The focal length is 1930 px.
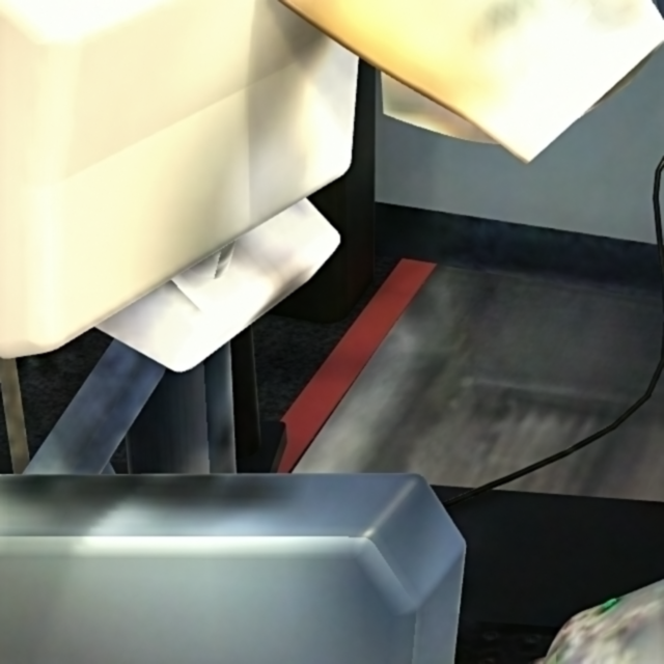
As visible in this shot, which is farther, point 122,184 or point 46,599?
point 46,599

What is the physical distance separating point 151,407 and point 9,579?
4.02 inches

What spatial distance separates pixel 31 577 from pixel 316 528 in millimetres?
75

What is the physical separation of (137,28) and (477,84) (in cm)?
8.4

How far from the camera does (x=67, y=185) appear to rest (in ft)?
1.283

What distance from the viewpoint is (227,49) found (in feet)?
1.383

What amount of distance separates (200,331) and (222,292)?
1.2 centimetres

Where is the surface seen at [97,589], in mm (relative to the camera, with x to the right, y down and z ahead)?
(-59, 65, 484)

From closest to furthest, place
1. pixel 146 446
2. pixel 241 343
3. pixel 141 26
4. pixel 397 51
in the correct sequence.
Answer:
1. pixel 141 26
2. pixel 397 51
3. pixel 146 446
4. pixel 241 343

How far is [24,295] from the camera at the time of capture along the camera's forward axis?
399 millimetres

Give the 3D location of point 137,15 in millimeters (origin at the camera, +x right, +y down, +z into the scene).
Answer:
(-39, -63, 386)

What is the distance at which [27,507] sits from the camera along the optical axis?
48.9cm

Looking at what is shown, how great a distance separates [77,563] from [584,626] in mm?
568

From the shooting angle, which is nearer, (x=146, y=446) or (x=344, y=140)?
(x=344, y=140)

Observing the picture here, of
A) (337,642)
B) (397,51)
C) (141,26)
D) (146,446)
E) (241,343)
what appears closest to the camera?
(141,26)

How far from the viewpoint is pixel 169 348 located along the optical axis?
0.490 meters

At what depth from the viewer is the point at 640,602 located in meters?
0.985

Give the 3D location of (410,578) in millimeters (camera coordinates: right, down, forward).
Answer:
(19, 60, 471)

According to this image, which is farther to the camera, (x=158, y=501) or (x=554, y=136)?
(x=158, y=501)

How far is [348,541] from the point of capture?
1.525ft

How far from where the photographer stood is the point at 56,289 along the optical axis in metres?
0.400

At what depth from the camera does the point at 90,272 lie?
1.338ft

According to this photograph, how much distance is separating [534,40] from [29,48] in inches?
5.08
